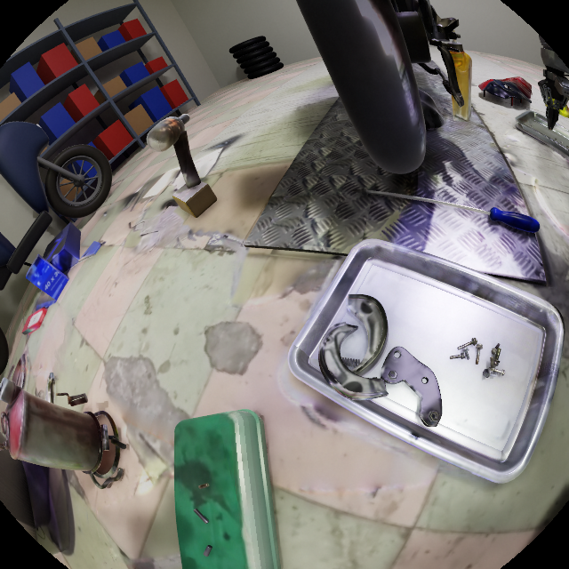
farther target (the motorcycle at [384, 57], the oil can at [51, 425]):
oil can
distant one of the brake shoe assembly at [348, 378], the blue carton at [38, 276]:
blue carton
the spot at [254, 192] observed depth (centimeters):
53.5
